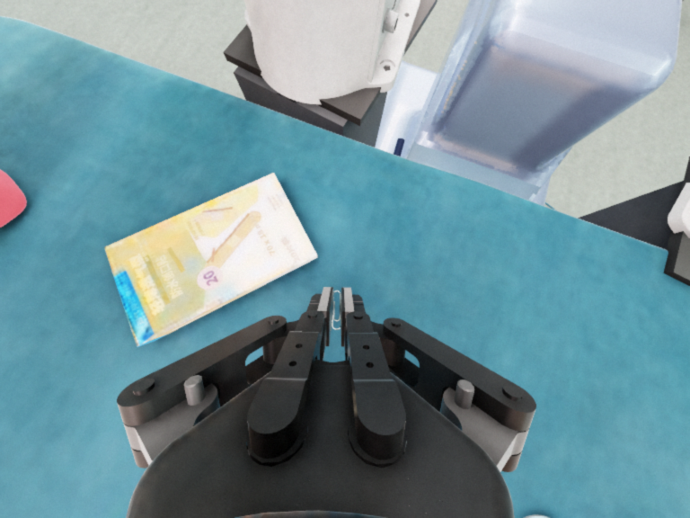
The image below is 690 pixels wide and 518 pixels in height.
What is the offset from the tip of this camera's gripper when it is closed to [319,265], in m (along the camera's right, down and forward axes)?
(-0.018, -0.025, 0.053)

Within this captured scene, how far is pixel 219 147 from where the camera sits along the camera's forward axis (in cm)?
22.4

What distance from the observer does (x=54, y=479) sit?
0.545 ft

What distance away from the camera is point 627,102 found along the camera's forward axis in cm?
25.7

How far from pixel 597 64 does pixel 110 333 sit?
0.550m

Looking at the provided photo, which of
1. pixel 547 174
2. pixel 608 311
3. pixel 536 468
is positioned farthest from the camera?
pixel 547 174

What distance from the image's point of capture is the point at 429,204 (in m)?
0.218

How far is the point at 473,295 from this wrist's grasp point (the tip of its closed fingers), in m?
0.133

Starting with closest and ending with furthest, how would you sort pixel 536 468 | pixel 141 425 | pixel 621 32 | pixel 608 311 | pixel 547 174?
pixel 141 425
pixel 536 468
pixel 608 311
pixel 621 32
pixel 547 174

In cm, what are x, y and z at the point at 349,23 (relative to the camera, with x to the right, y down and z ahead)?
(0.4, -19.4, 18.1)

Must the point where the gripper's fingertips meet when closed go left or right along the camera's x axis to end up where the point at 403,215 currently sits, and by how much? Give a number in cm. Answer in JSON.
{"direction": "right", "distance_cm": 6.3}

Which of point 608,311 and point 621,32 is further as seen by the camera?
point 621,32

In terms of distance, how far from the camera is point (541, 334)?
196 millimetres

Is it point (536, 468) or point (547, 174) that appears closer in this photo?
point (536, 468)

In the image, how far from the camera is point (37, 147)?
219 millimetres

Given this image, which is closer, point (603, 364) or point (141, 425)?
point (141, 425)

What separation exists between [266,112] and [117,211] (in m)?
0.174

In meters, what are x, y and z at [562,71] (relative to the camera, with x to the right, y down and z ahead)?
(0.249, -0.214, 0.251)

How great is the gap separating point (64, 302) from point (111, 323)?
4.7 centimetres

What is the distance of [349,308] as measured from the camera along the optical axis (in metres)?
0.121

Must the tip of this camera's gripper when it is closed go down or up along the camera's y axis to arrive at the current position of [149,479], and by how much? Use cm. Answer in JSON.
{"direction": "down", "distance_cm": 1.6}

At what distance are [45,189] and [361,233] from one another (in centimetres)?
30.6

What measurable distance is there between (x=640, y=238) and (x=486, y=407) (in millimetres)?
363

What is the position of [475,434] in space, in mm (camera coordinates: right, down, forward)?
(38, 51, 64)

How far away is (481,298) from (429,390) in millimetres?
147

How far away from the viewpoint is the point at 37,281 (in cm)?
19.4

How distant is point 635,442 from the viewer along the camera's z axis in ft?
0.596
